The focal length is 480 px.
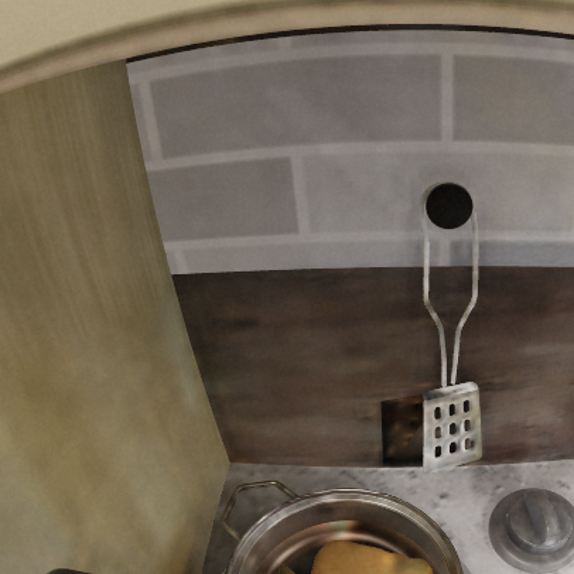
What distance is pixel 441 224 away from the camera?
16.6 centimetres

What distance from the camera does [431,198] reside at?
0.163 m

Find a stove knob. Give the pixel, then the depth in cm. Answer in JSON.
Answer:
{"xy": [536, 512], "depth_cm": 20.0}

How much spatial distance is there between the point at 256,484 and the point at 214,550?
0.057 m

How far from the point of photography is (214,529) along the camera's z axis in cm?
24.5

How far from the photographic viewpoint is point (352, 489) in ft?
0.660

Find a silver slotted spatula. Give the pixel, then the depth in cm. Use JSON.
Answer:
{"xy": [429, 458], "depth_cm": 21.9}

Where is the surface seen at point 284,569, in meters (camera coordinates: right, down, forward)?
(-0.004, 0.123, 0.187)

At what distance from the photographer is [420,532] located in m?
0.183

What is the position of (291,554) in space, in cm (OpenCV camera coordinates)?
(-0.1, 12.6, 20.5)

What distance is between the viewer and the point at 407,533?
0.636 feet

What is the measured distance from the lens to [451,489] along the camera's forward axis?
244 mm

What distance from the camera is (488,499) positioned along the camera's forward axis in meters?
0.232
